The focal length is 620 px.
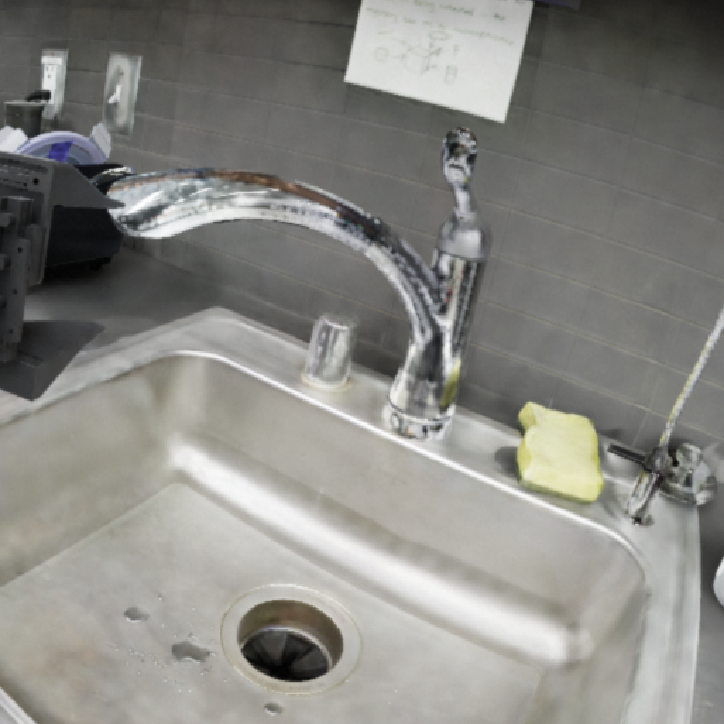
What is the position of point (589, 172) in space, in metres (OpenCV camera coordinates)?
(0.214, -0.170, 0.535)

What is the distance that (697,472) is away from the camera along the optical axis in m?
0.545

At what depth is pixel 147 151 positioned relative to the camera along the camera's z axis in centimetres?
75.5

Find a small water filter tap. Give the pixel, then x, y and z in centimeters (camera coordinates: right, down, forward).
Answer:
[658, 474], at (24.0, 9.3, 46.2)

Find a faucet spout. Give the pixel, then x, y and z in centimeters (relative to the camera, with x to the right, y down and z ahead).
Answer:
(441, 287), at (6.2, -5.8, 48.5)

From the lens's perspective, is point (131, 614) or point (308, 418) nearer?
point (131, 614)

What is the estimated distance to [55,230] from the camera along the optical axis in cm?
57.1

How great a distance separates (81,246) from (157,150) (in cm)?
20.5

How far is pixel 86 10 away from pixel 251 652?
0.847 m

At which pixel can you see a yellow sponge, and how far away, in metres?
(545,469), 0.478 metres

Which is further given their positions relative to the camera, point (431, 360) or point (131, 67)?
point (131, 67)

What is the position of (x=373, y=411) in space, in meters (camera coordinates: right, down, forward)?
(0.010, 0.044, 0.558)

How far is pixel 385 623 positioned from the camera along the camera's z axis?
50.9 cm

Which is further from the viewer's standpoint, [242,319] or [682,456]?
[242,319]

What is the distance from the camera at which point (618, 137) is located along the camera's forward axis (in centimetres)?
51.2

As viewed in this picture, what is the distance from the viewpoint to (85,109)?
783mm

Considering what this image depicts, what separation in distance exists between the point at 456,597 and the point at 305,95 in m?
0.532

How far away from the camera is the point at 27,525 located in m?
0.471

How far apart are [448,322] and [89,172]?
1.396 ft

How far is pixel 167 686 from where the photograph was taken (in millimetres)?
399
